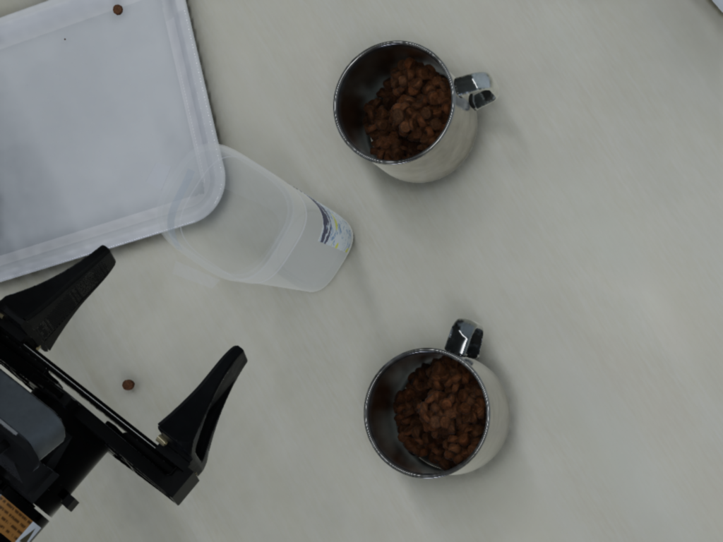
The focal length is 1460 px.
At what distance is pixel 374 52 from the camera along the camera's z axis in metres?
0.953

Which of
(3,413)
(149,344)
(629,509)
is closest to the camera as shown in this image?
(3,413)

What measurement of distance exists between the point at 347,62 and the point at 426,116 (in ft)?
0.318

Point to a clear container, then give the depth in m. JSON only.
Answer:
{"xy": [272, 233], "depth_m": 1.026}

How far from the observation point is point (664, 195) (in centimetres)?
96.5

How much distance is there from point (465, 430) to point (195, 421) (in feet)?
0.630

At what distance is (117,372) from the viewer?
105.8cm

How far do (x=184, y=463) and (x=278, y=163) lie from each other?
27.7 cm

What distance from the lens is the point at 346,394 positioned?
1.010 metres

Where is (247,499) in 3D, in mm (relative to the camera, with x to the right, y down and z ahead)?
(-79, 159, 1021)

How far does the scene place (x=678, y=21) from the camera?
38.38 inches

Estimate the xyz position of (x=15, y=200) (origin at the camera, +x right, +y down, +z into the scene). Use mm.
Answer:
(-258, -52, 1091)

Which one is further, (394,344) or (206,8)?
(206,8)

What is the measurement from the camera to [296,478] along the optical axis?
1.013 meters

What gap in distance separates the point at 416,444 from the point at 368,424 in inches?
2.22

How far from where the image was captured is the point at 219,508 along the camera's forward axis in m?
1.026

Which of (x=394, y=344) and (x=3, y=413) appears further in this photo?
(x=394, y=344)

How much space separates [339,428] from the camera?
3.308 feet

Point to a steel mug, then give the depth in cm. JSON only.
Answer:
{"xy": [369, 74], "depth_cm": 98.4}
